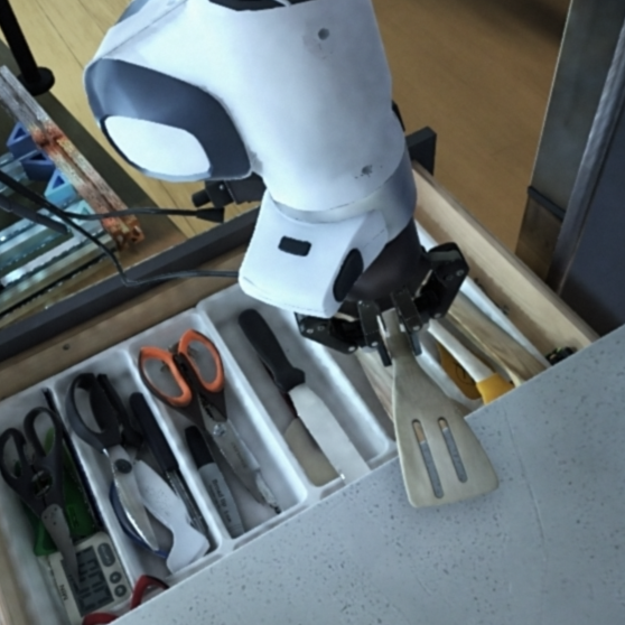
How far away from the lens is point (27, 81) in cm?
117.1

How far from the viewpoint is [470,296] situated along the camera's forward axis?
85.1cm

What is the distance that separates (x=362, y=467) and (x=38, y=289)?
0.48m

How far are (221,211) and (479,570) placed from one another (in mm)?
330

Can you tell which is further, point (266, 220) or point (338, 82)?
point (266, 220)

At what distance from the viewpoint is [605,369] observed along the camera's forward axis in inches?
25.43

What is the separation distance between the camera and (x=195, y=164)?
41.4 cm

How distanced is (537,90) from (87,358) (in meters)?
1.83

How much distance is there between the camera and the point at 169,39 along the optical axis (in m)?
0.37

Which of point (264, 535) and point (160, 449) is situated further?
point (160, 449)

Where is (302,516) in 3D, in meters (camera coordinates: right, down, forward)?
(-0.008, 0.164, 0.586)

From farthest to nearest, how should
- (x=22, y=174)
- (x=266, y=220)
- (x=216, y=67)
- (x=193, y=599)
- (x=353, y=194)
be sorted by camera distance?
1. (x=22, y=174)
2. (x=193, y=599)
3. (x=266, y=220)
4. (x=353, y=194)
5. (x=216, y=67)

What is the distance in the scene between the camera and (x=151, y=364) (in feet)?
2.84

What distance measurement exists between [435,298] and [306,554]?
0.22 m

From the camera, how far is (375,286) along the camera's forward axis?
19.38 inches

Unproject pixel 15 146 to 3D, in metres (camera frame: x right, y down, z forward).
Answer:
(-0.424, -0.237, 1.044)

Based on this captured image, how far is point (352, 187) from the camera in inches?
16.29

